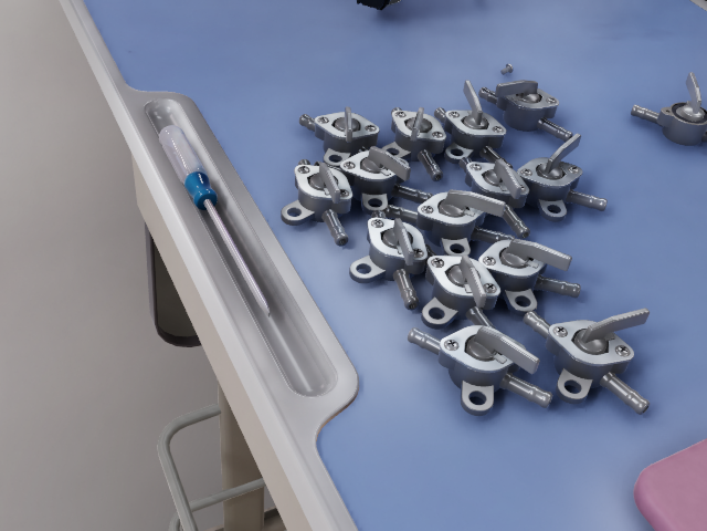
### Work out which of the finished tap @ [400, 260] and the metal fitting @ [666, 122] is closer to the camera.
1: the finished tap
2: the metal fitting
1

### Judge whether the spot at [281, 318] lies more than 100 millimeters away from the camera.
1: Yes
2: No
1

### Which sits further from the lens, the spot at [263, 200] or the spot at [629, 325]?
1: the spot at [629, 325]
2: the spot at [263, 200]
2

